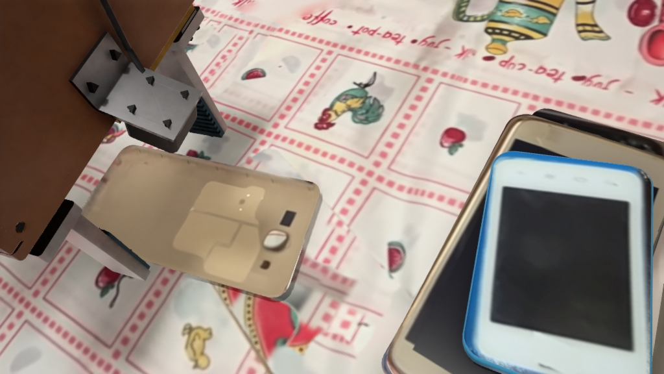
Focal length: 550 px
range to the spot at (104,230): 26.6 cm
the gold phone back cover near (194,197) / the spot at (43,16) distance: 16.7 cm
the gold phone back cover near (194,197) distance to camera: 35.1 cm
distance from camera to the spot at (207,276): 31.5 cm
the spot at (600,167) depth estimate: 24.5 cm
